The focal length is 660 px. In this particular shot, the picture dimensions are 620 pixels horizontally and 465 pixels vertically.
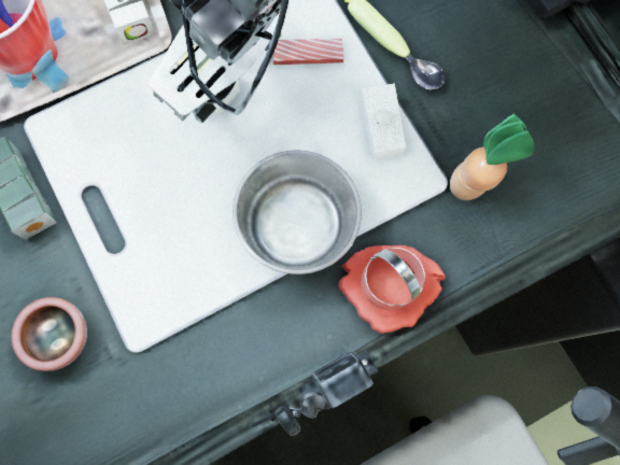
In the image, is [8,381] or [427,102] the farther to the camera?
[427,102]

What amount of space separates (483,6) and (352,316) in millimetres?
378

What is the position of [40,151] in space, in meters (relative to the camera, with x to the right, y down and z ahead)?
(-0.282, -0.085, 0.675)

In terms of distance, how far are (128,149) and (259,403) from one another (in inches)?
11.50

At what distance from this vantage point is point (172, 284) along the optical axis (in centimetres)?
64.9

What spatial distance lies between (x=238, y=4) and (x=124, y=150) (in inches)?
11.00

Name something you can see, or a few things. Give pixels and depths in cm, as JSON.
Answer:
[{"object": "red cup", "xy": [36, 55], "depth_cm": 65.2}, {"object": "metal bowl", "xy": [291, 197], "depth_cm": 67.4}, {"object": "carrot", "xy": [505, 148], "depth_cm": 58.8}, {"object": "pink striped block", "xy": [325, 55], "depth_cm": 70.5}, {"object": "red rimmed round bowl", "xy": [33, 338], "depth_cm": 62.5}, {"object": "white rectangular block", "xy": [382, 122], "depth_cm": 67.4}]

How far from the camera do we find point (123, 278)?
0.648 metres

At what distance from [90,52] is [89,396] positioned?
0.366 meters

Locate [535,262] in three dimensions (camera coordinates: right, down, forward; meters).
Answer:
(0.228, 0.030, 0.680)

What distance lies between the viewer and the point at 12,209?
628mm

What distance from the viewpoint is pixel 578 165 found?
706 millimetres

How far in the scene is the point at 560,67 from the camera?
2.404 feet

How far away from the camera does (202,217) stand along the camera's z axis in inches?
26.23

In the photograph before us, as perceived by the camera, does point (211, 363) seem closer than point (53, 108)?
Yes

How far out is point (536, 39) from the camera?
29.12 inches

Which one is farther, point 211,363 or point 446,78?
point 446,78

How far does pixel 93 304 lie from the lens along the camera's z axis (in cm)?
64.8
